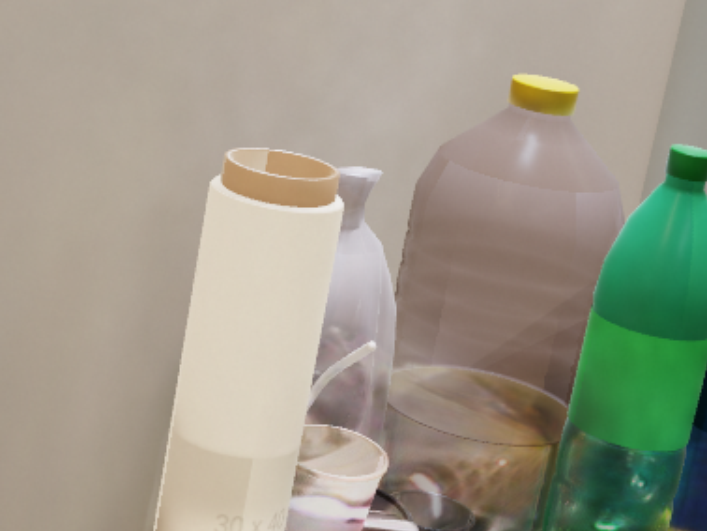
Question: depth of point [457, 453]
Reply in plain English.
Answer: Estimated at 1.35 metres.

Question: depth of the green plastic bottle at [640, 444]
Reply in plain English.
Answer: Estimated at 1.30 metres.

Question: depth of point [612, 419]
Reply in plain English.
Answer: Estimated at 1.30 metres.

Question: depth of point [221, 339]
Reply in plain English.
Answer: Estimated at 1.05 metres.

